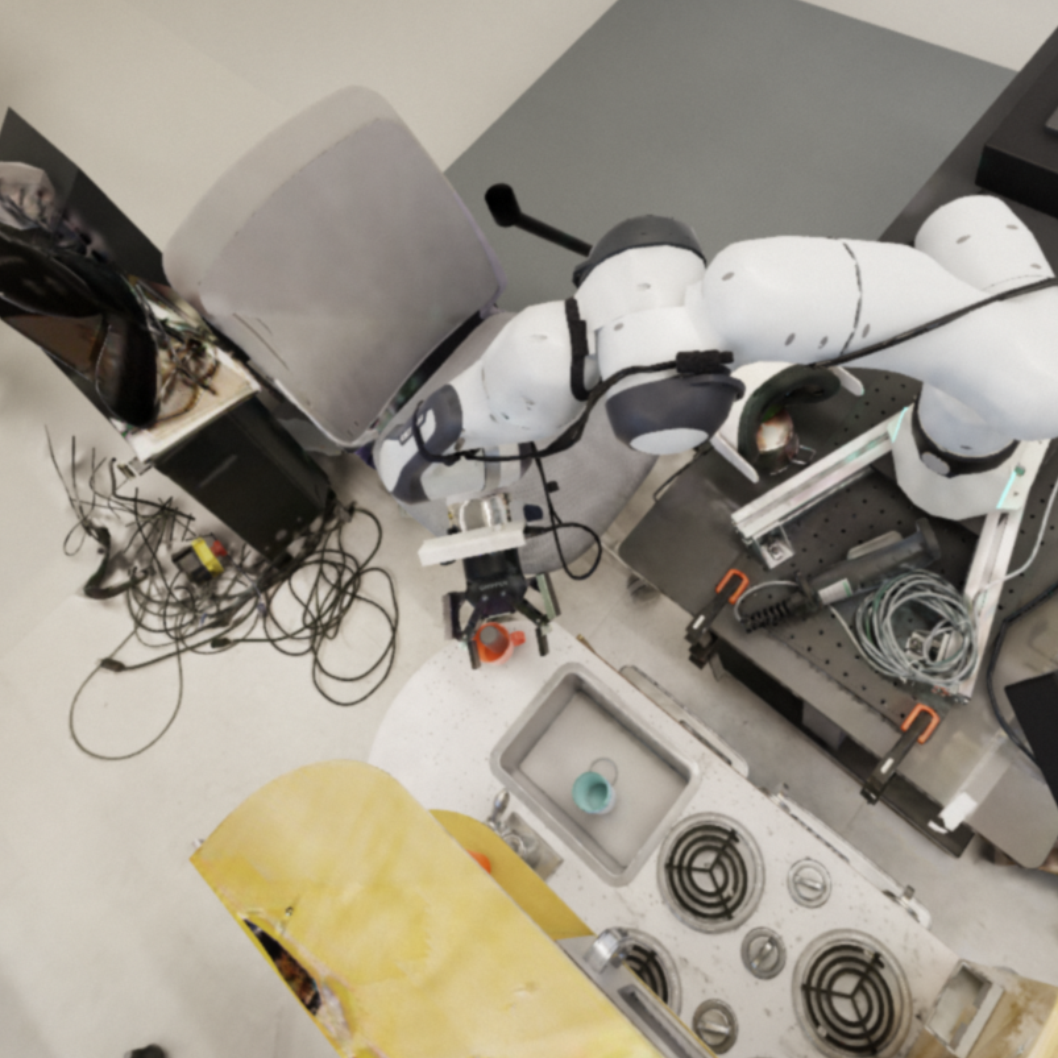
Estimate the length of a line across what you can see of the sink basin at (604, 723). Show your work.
Physical size ≈ 25.4 cm
Edge pixels: (521, 712), (666, 835)
Apparent size = √((666 − 521)² + (835 − 712)²) = 190 px
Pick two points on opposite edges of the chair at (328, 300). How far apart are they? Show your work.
Physical size ≈ 43.3 cm
Edge pixels: (262, 370), (445, 177)
Apparent size = √((445 − 262)² + (370 − 177)²) = 266 px
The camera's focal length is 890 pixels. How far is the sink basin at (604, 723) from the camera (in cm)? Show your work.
Distance from the camera = focal length × physical size ÷ apparent size = 890 × 25.4 ÷ 190 = 119.0 cm
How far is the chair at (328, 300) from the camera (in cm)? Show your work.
Distance from the camera = focal length × physical size ÷ apparent size = 890 × 43.3 ÷ 266 = 144.9 cm
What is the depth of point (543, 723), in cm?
128.7
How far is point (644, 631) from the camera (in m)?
1.850
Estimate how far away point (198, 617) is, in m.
2.035
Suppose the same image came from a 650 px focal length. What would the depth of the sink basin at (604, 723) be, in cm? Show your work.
Distance from the camera = focal length × physical size ÷ apparent size = 650 × 25.4 ÷ 190 = 86.9 cm
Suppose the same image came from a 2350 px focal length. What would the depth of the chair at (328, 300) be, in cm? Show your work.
Distance from the camera = focal length × physical size ÷ apparent size = 2350 × 43.3 ÷ 266 = 382.5 cm
